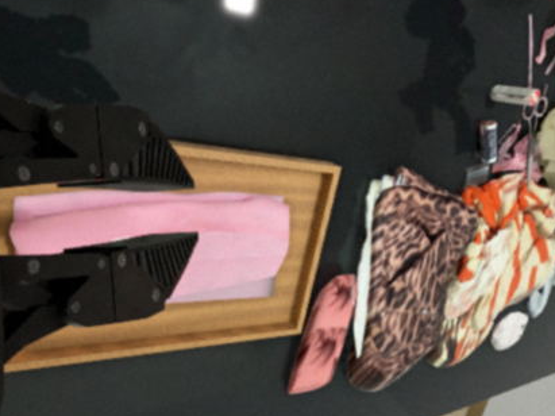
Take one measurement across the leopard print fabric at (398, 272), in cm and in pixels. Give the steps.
Real size ≈ 33.6 cm
Edge pixels: (358, 388), (430, 183)
Apparent size = √((430 − 358)² + (388 − 183)²) = 217 px
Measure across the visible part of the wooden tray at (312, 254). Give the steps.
Real size ≈ 20.7 cm
Edge pixels: (295, 331), (332, 172)
Apparent size = √((332 − 295)² + (331 − 172)²) = 163 px
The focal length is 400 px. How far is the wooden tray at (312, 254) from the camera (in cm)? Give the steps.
Depth = focal length × real size / apparent size = 400 × 20.7 / 163 = 50.8 cm
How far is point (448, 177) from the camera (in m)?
0.577
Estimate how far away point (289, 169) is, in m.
0.437
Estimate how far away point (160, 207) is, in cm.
36.6
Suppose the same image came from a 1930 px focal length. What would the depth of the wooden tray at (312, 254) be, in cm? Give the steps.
Depth = focal length × real size / apparent size = 1930 × 20.7 / 163 = 245.1 cm
